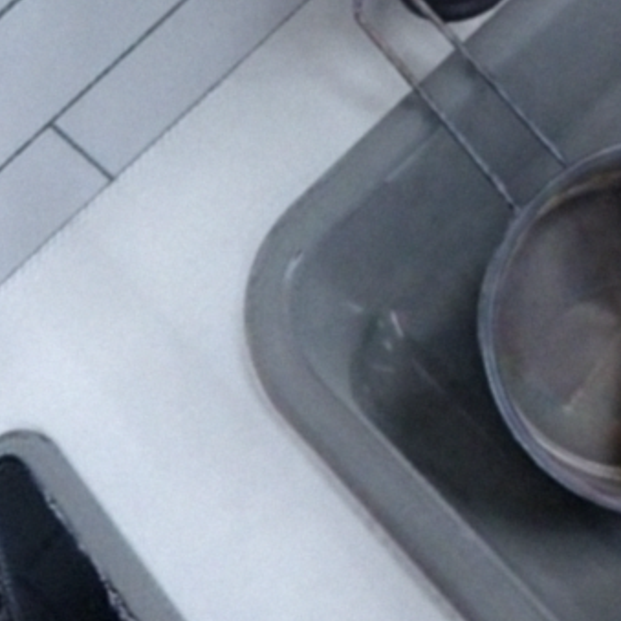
The real-world distance between pixel (110, 129) and pixel (295, 521) is approximately 0.116m.
The z-distance from the camera to pixel (123, 596) is 0.225m.
The camera is separated from pixel (110, 129) by 0.249m.
Looking at pixel (21, 350) and pixel (68, 68), the one further back is pixel (21, 350).
The picture puts pixel (196, 521) at a depth of 0.231m.
The camera is separated from pixel (295, 521) by 0.225m.
From the viewpoint of this photo, pixel (129, 24) is 0.225m away.
